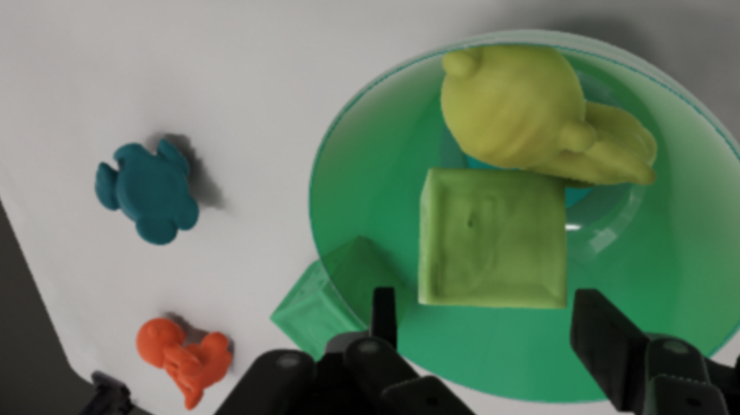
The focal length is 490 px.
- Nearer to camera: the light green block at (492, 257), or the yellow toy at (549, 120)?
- Going with the yellow toy.
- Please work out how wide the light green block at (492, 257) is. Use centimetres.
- About 5.8cm across.
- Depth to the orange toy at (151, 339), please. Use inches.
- Somewhere near 16.6in.
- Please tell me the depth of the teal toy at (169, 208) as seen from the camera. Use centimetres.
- 29.9cm or so.
